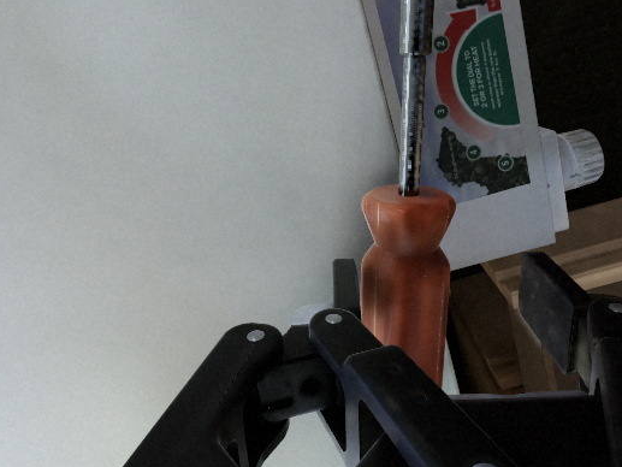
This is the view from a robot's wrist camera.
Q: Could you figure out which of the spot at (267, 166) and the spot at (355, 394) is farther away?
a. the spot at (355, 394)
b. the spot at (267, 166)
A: b
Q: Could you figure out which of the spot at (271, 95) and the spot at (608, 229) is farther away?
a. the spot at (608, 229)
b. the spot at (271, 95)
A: a
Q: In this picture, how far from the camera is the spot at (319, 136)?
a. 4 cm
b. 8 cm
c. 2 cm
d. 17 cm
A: d
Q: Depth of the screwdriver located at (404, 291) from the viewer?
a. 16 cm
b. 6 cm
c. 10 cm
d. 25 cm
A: a
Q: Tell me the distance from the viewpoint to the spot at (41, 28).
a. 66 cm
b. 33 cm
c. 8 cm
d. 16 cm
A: d
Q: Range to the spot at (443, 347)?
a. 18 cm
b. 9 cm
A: a
